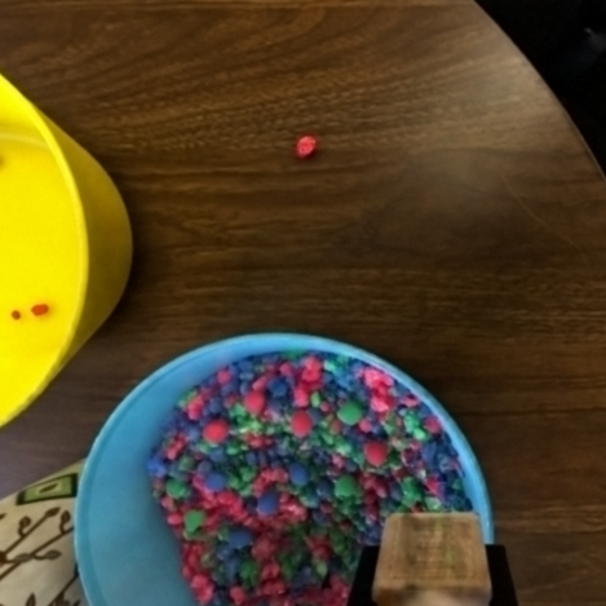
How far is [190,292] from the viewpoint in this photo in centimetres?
26.7

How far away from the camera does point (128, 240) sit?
255mm

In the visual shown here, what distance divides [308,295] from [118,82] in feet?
0.502

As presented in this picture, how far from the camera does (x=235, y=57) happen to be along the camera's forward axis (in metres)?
0.233

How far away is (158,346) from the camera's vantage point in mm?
280

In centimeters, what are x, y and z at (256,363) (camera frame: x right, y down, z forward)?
(-1.3, 2.5, 21.4)

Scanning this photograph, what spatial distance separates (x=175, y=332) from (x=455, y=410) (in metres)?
0.164

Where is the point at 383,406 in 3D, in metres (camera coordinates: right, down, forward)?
(0.040, 0.043, 0.186)

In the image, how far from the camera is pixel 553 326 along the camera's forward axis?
0.198 m

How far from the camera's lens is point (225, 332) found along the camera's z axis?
0.265 meters

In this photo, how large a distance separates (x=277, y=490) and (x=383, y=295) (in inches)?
4.31

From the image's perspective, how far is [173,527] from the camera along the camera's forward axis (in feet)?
0.831

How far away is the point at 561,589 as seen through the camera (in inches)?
8.82

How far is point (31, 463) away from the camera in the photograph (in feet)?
1.053

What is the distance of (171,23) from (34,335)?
0.187 meters

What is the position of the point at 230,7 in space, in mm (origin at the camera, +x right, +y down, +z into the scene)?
(-32, -159, 229)

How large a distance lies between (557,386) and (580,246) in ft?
0.261
